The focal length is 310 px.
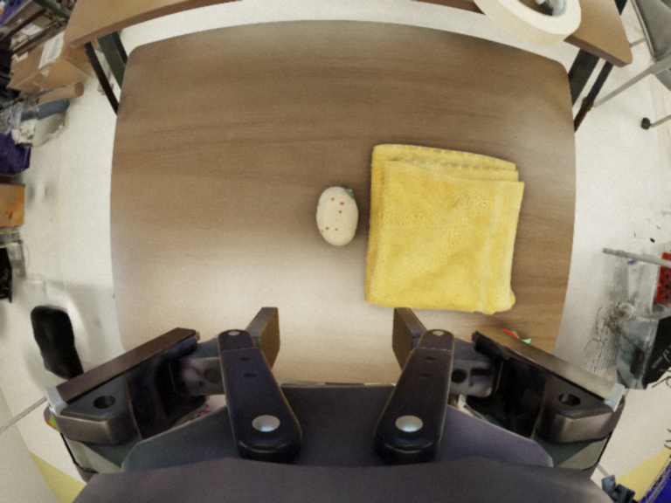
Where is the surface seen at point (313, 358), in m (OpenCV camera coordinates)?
(-0.027, 0.129, 0.355)

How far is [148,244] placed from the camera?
34.2 centimetres

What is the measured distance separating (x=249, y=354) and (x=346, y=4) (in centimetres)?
130.5

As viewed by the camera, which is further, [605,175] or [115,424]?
[605,175]

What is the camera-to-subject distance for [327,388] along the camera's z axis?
72mm

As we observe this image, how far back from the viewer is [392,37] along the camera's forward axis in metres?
0.303

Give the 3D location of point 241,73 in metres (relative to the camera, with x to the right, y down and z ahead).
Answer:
(-0.112, -0.212, 0.313)

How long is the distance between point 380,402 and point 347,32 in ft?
1.249

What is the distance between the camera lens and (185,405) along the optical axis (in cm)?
8.7

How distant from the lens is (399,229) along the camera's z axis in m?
0.308

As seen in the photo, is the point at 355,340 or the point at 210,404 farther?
the point at 210,404

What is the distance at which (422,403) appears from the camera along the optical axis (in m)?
0.053

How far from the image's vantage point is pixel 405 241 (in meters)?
0.313

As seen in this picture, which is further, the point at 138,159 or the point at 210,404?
the point at 210,404

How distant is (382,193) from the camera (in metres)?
0.307

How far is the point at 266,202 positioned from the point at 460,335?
0.918 ft

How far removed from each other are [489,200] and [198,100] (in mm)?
358
